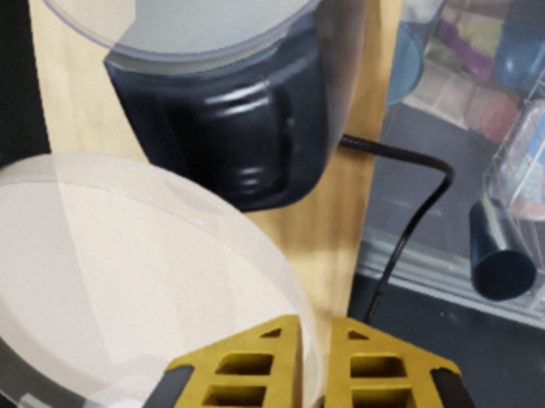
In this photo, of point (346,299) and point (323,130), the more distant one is point (346,299).
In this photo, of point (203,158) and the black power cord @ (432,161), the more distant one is the black power cord @ (432,161).
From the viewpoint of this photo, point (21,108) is 0.262 metres away.
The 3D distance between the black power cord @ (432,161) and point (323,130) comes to 0.149 metres.
